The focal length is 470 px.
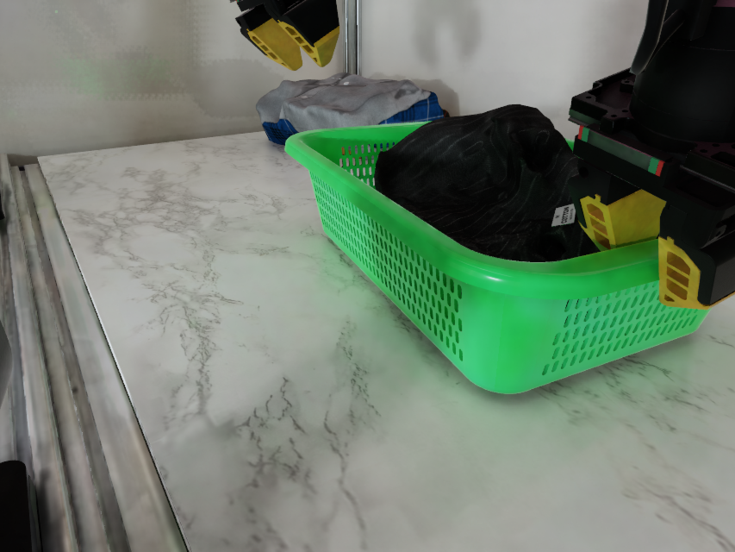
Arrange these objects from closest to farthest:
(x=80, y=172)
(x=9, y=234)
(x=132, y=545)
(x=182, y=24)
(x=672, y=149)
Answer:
(x=672, y=149), (x=132, y=545), (x=9, y=234), (x=80, y=172), (x=182, y=24)

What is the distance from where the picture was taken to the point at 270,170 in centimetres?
74.2

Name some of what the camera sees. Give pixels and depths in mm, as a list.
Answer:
- grey folded shirt [379,101]: 765 mm
- green plastic basket [522,325]: 248 mm

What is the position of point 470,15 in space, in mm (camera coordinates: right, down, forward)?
(186, -468, 853)

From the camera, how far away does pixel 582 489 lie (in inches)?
9.12

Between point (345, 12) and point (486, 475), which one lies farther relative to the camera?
point (345, 12)

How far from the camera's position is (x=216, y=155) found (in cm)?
82.4

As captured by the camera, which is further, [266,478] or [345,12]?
[345,12]

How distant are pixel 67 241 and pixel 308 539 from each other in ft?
1.58

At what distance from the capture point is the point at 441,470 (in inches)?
9.48

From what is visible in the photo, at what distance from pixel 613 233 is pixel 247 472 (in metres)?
0.22

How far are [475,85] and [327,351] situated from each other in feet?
2.39

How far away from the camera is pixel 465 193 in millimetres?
445

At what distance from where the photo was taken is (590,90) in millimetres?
218

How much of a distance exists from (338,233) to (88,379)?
23.6 cm

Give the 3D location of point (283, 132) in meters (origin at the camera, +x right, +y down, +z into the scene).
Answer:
(-0.151, -0.259, 0.855)

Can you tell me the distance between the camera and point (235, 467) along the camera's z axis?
241 millimetres

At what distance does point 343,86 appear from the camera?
0.81 metres
